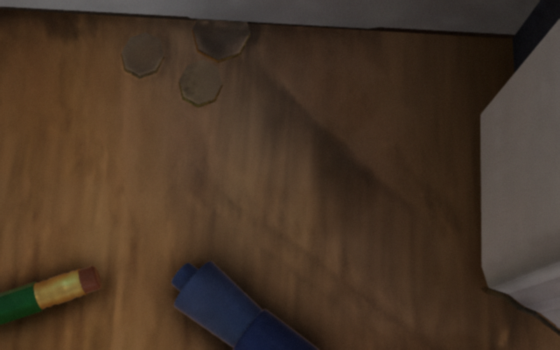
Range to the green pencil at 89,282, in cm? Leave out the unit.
20.1
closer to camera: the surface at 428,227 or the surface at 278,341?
surface at 278,341
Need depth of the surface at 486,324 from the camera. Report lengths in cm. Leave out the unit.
20.8
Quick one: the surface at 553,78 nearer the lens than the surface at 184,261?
yes
